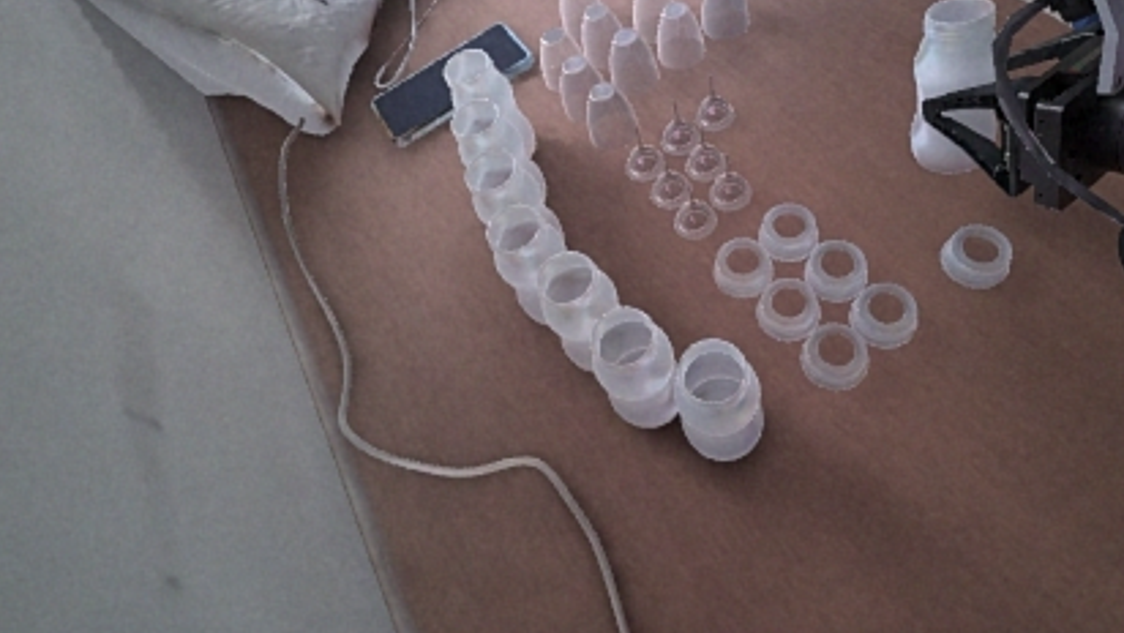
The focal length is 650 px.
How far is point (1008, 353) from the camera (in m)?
0.426
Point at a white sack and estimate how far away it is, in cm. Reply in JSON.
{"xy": [219, 4], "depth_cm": 58.7}
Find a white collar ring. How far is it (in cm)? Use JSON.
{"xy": [746, 282], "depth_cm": 46.5}
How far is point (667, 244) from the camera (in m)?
0.515
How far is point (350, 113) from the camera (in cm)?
66.0
